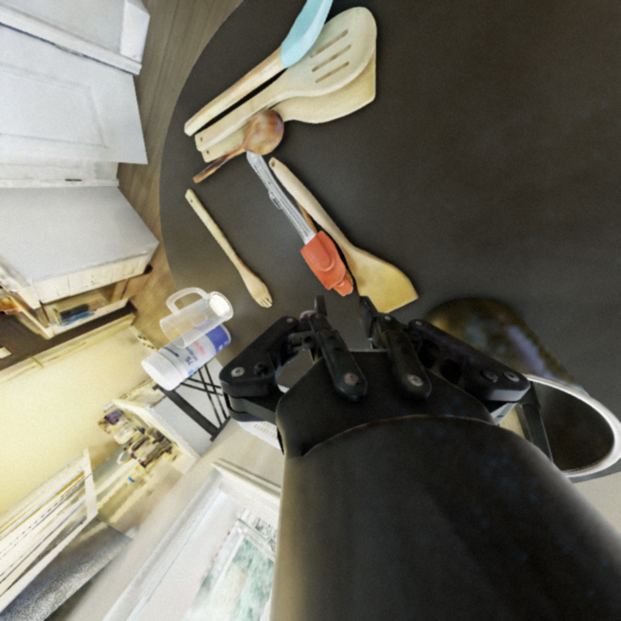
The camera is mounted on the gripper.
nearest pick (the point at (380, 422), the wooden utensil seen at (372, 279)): point at (380, 422)
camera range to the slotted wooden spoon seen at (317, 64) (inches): 8.7
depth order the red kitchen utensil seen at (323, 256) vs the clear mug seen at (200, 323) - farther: clear mug
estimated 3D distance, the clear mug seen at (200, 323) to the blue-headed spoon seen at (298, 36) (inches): 19.6
